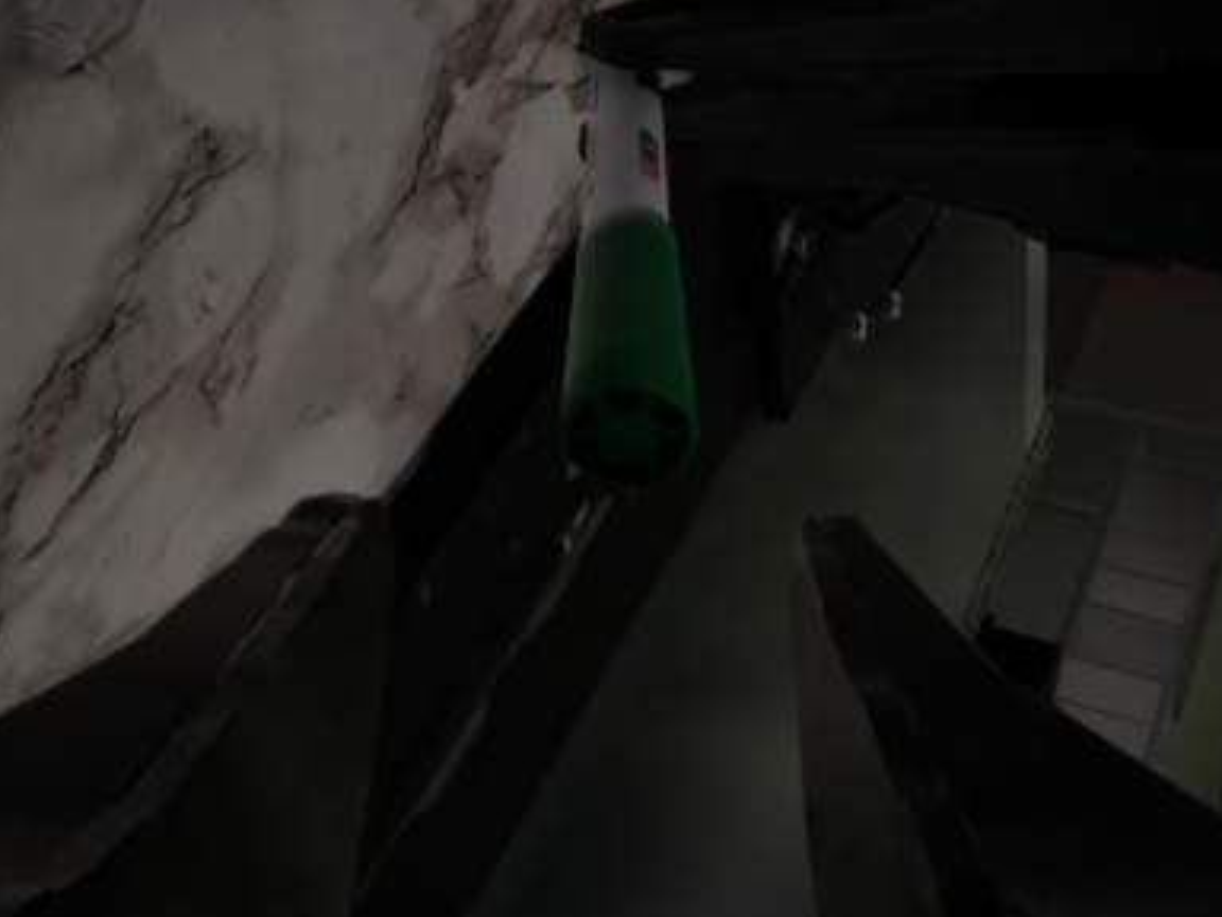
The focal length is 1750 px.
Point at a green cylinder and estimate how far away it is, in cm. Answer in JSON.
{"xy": [625, 396], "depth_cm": 15.6}
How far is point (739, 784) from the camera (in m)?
0.716
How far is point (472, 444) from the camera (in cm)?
46.1
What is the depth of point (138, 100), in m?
0.318
